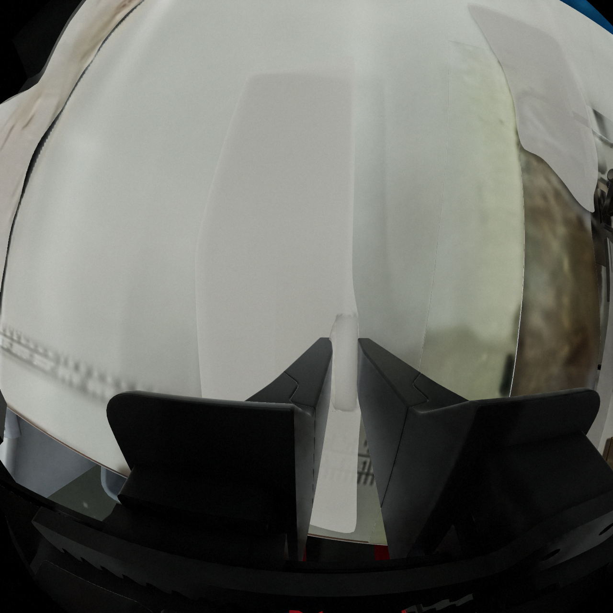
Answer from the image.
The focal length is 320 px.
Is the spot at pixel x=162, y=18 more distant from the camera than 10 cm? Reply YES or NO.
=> YES
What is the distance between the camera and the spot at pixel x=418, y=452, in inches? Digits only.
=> 2.1
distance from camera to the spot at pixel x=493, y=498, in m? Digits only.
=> 0.033
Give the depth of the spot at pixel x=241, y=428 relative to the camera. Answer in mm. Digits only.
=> 38
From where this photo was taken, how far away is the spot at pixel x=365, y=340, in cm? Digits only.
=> 10.4
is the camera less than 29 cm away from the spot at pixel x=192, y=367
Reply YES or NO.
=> YES
